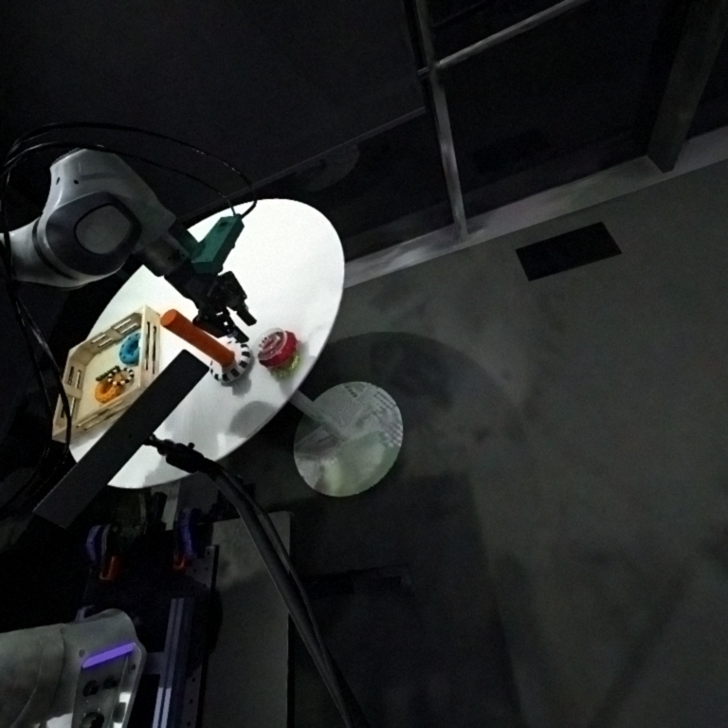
measured distance the spot at (118, 571) to the orange post at (227, 371): 17.3 in
closer to viewer the orange post at (227, 371) vs the spot at (84, 359): the orange post at (227, 371)
further back: the spot at (170, 643) or the spot at (311, 272): the spot at (311, 272)
depth to the spot at (118, 571): 28.2 in
lens-to-spot at (80, 387) distance: 40.7 in
est. distance the spot at (170, 643) to the spot at (80, 387): 30.3 in
